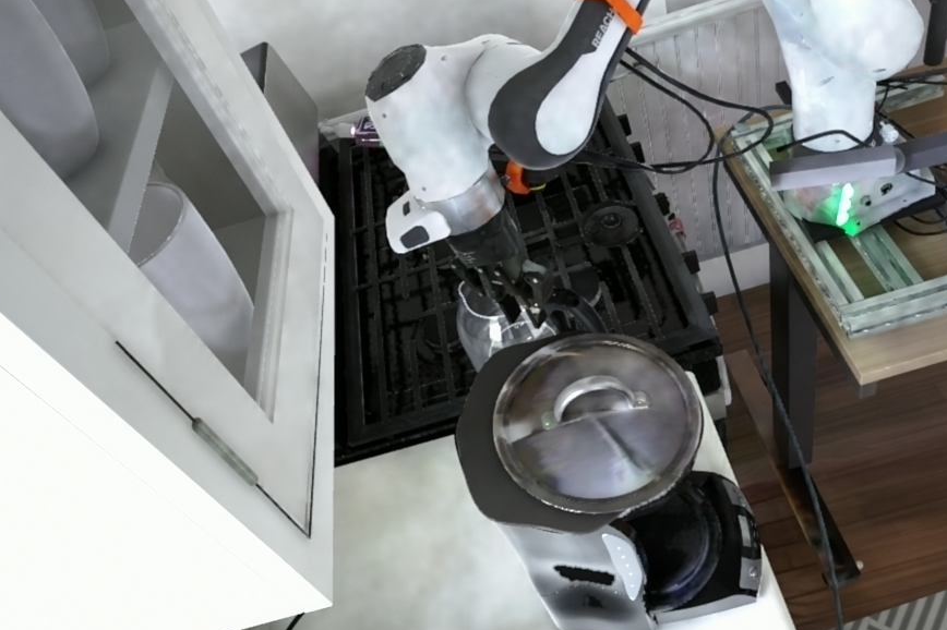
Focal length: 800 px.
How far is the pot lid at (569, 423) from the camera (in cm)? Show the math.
Physical span ≈ 19.0 cm
Opposite edges: (493, 423), (701, 423)
Span in pixels = 701 − 493 = 208 px
Depth = focal length × physical span ÷ span in pixels = 800 × 19.0 ÷ 208 = 73.1 cm
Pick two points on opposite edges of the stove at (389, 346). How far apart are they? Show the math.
Physical span ≈ 16.7 cm
Opposite edges: (344, 351), (447, 341)
Span in pixels = √((447 − 344)² + (351 − 341)²) = 103 px
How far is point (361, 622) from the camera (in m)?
0.983
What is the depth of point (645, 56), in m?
1.754
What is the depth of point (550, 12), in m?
1.625
